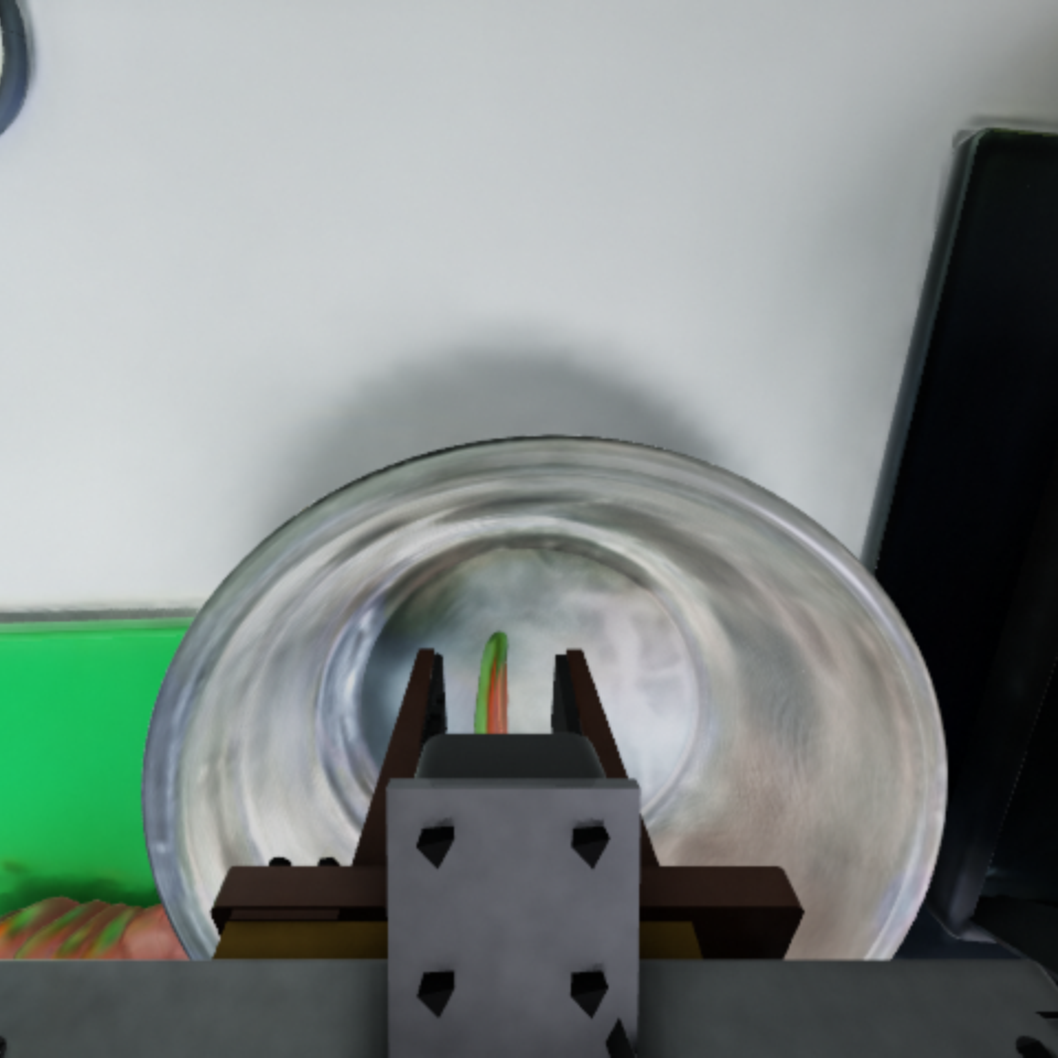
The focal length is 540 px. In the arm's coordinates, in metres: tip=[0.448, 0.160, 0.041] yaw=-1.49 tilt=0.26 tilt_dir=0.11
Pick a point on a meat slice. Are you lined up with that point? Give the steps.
Meat slice: at (47, 940)
Going straight down, the gripper lands at: (498, 614)
Offset right in the picture ≈ -0.184 m
Offset up in the picture ≈ -0.136 m
Picture right, in the arm's axes = (cos(yaw), sin(yaw)) = (cos(-1.49), sin(-1.49)) = (0.081, -0.997)
Picture up, in the arm's axes = (-sin(yaw), cos(yaw)) = (0.997, 0.081)
Move = offset right · picture right + offset up · picture up = -0.184 · (0.081, -0.997) + (-0.136) · (0.997, 0.081) = (-0.150, 0.172) m
Target = tip + move = (0.448, 0.160) + (-0.150, 0.172) = (0.298, 0.332) m
Length of the move = √((-0.150)² + 0.172²) = 0.228 m
Lined up (within 0.02 m)? 0.228 ≥ 0.02, so no
